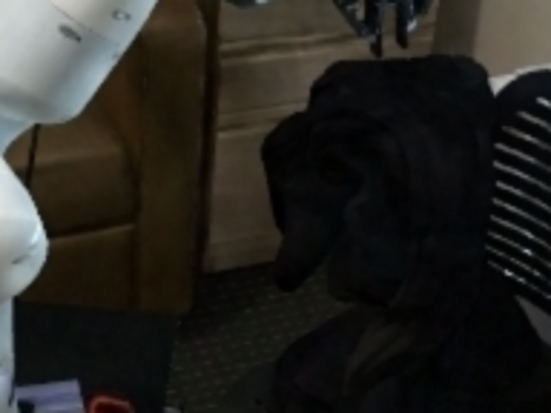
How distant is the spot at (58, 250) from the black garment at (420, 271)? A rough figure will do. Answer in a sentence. As the crow flies, the black garment at (420, 271) to the spot at (58, 250) is 3 ft.
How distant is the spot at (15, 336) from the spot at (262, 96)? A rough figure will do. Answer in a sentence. As the crow flies, the spot at (262, 96) to the spot at (15, 336) is 4 ft.
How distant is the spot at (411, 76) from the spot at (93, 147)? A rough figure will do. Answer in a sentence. As the crow flies, the spot at (93, 147) to the spot at (411, 76) is 3 ft.
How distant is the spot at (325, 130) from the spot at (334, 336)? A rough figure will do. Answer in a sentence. As the crow flies, the spot at (334, 336) to the spot at (325, 130) is 1 ft.
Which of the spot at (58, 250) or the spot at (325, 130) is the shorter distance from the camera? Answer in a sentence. Of the spot at (58, 250) and the spot at (325, 130), the lower depth value goes to the spot at (325, 130).
